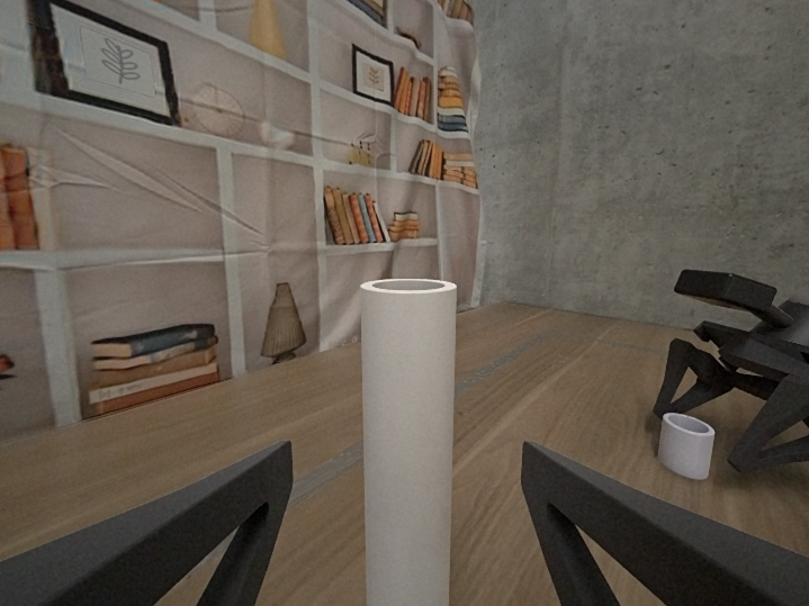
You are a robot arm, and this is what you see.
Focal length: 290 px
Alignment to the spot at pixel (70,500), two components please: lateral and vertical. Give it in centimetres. 26.3 centimetres left and 13.9 centimetres down, roughly.
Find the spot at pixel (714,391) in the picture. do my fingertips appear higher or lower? The fingertips are lower in the picture.
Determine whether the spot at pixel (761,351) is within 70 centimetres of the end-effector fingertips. Yes
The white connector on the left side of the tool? No
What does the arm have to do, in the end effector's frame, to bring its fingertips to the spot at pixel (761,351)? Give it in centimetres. You'd move 29.2 centimetres right, 2.5 centimetres down and 15.6 centimetres forward.
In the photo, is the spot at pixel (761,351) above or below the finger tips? In the photo, the spot at pixel (761,351) is above the finger tips.
